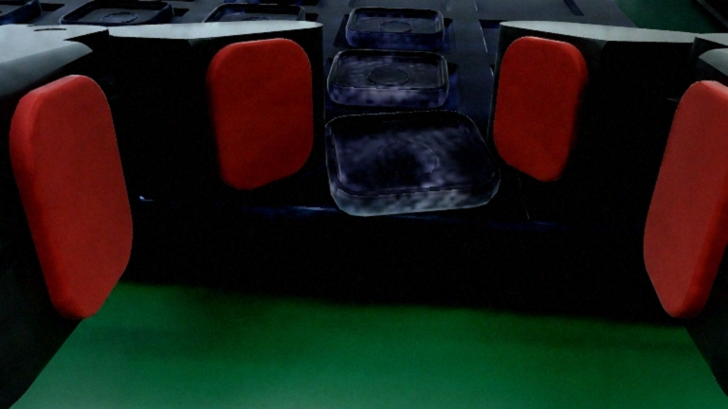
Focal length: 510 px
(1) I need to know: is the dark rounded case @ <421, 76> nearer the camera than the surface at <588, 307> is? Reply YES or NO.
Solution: NO
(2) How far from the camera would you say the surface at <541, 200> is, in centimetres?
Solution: about 16 centimetres
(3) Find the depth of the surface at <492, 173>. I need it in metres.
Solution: about 0.14 metres
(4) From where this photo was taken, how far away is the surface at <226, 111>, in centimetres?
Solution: about 11 centimetres
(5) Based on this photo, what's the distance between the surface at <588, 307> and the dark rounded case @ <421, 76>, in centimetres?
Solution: about 11 centimetres
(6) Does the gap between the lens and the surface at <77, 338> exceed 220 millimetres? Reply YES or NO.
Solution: NO
